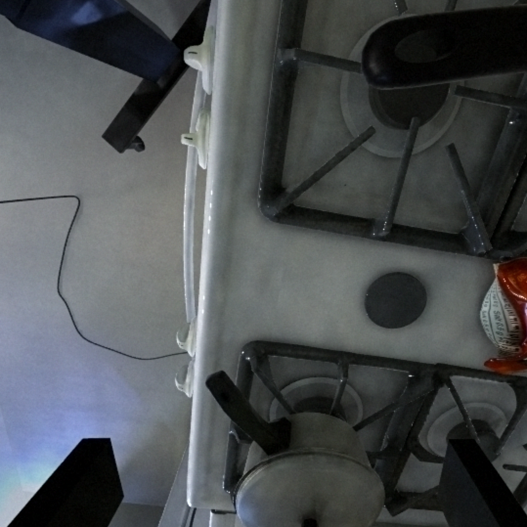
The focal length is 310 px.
Input: What's the camera's distance to the spot at pixel x=226, y=457?
[a] 236 mm
[b] 414 mm
Output: [b] 414 mm
Input: Before approaching the silver lidded cookware at x=340, y=504, how far must I move horizontally and vertically to be lined up?
[a] right by 46 mm / up by 239 mm
[b] right by 46 mm / down by 239 mm
[c] left by 46 mm / down by 239 mm
[d] left by 46 mm / up by 239 mm
Output: [b] right by 46 mm / down by 239 mm
Input: Operator question: how far should I jog the arm left/right and up/down to center on the spot at pixel x=226, y=457?
[a] right by 94 mm / down by 289 mm
[b] right by 94 mm / up by 289 mm
[c] left by 94 mm / down by 289 mm
[d] left by 94 mm / up by 289 mm
Output: [c] left by 94 mm / down by 289 mm
Input: Along the approach direction, how far is the stove grate at x=251, y=356 past the fingertips?
[a] 225 mm
[b] 123 mm
Output: [a] 225 mm
Input: Identify whether the stove grate at x=251, y=356 is left or right of the gripper in the image.
[a] right
[b] left
Output: [b] left
Input: find the forward offset of the silver lidded cookware at x=340, y=504 from the fingertips along the gripper's axis
[a] 75 mm
[b] 146 mm
[c] 20 mm
[d] 39 mm
Output: [b] 146 mm
